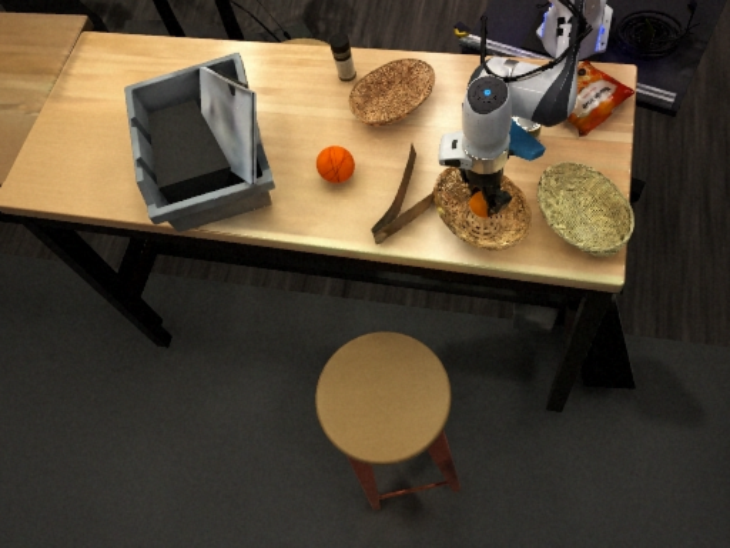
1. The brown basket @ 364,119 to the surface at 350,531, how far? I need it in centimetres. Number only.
133
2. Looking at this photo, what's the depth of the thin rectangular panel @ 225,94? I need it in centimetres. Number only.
148
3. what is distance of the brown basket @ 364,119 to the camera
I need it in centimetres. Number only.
161
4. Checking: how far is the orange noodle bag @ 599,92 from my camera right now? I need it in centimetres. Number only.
157
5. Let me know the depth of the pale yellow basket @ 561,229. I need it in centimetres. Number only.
146
